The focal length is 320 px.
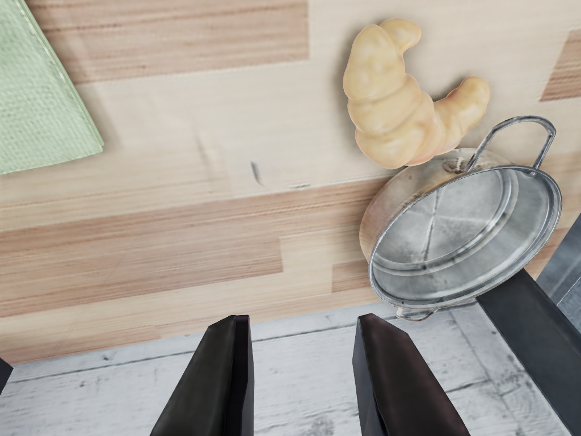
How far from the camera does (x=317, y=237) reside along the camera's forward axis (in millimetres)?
182

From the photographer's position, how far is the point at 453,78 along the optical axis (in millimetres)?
135

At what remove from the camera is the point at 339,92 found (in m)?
0.13

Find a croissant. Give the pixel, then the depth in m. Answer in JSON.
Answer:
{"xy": [423, 134], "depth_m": 0.120}

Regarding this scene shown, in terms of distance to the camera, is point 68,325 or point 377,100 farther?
point 68,325

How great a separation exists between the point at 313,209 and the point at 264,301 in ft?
0.26

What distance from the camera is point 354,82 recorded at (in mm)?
115

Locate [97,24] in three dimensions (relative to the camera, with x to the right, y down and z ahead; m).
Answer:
(-0.062, -0.062, 0.104)

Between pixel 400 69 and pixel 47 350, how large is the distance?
257 mm

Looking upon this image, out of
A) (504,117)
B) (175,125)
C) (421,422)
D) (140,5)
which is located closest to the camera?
(421,422)

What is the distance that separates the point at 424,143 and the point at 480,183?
7.2 cm

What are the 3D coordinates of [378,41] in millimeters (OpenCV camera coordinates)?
(29, -58, 107)

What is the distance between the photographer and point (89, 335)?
0.21m

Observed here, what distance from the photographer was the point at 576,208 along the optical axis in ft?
0.66

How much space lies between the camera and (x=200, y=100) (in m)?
0.12

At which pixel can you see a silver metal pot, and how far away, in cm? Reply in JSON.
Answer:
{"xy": [443, 221], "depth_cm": 18.7}

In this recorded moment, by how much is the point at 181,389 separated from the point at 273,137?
0.10 m

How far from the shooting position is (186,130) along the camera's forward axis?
13.1 cm

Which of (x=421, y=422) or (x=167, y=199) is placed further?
(x=167, y=199)
